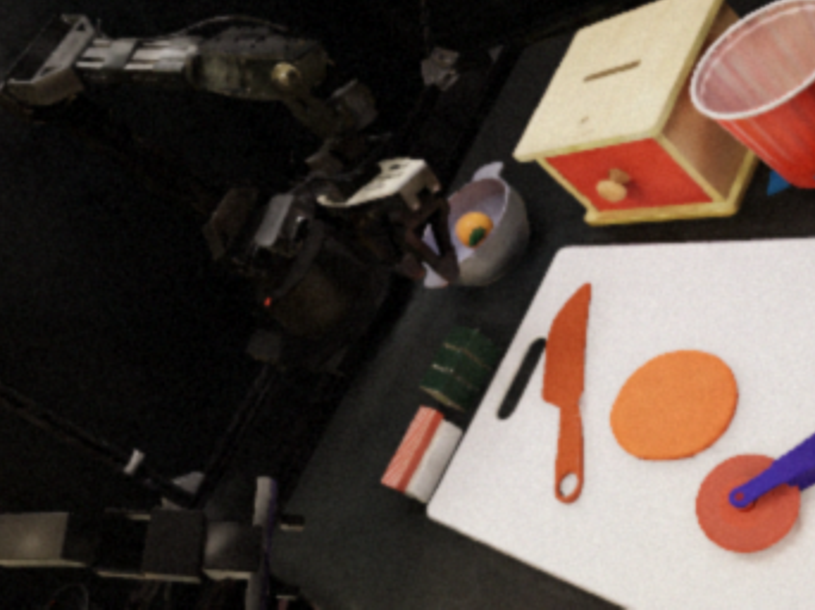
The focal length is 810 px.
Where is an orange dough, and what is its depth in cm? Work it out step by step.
Position in the image: (644, 420)
Edges: (612, 406), (735, 406)
Apparent size = 735 - 612 = 123 px
True size ≈ 8.6 cm
Depth = focal length * true size / apparent size = 810 * 8.6 / 123 = 56.6 cm
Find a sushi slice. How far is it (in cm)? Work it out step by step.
Position in the image: (473, 346)
Edges: (450, 331), (497, 358)
Apparent size = sqrt((497 - 450)^2 + (358 - 331)^2) = 54 px
True size ≈ 4.9 cm
Depth = focal length * true size / apparent size = 810 * 4.9 / 54 = 73.5 cm
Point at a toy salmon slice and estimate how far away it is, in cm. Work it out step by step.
Position in the image: (430, 418)
Edges: (391, 488), (433, 410)
Apparent size = sqrt((433 - 391)^2 + (488 - 410)^2) = 89 px
True size ≈ 7.7 cm
Depth = focal length * true size / apparent size = 810 * 7.7 / 89 = 70.1 cm
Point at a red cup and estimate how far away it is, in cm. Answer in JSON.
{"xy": [766, 86], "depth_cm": 58.1}
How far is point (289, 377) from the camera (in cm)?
104.6
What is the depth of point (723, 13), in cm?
62.5
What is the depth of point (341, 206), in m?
0.704
